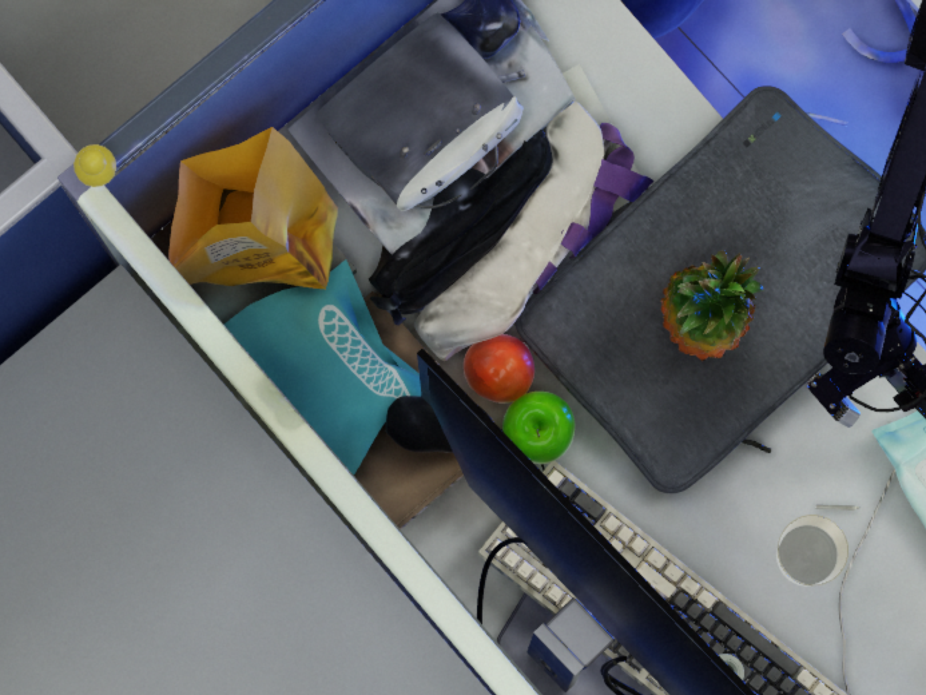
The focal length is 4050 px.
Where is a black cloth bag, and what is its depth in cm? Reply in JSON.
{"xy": [408, 278], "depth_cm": 455.3}
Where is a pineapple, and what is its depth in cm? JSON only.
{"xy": [718, 301], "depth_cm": 448.4}
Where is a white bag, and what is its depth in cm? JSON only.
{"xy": [580, 187], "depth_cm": 459.9}
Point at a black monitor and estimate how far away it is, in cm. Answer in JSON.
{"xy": [671, 658], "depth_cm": 414.2}
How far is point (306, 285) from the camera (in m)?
4.548
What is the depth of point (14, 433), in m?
4.592
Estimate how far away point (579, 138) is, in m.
4.607
